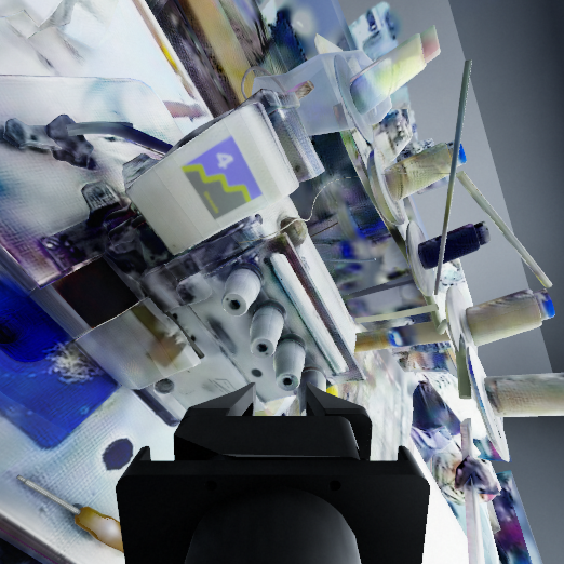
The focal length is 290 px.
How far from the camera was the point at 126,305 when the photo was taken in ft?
0.76

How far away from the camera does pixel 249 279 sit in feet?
0.62

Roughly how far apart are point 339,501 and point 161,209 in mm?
168

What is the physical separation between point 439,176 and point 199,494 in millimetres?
489

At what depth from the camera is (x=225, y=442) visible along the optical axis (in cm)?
10.8

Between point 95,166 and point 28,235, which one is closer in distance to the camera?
point 28,235

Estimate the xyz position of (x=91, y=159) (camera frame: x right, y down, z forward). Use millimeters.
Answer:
(-152, -98, 231)

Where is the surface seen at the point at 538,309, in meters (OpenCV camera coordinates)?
(0.365, 0.038, 0.398)

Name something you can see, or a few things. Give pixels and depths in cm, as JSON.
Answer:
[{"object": "grey tapered cylinder", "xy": [294, 357], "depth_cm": 20.8}, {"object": "black thread cone", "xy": [454, 247], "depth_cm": 47.6}, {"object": "translucent curved sheet", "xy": [329, 69], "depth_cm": 40.5}]

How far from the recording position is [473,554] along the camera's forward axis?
25.6cm

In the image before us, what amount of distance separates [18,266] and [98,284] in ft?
0.17

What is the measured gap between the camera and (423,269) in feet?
1.68

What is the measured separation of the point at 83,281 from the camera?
22.7 cm

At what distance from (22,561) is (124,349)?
0.701ft

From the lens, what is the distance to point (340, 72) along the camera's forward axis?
40.7 centimetres

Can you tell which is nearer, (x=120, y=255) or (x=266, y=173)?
(x=266, y=173)

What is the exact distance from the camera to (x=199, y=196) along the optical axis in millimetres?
164

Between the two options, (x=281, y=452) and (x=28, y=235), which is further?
(x=28, y=235)
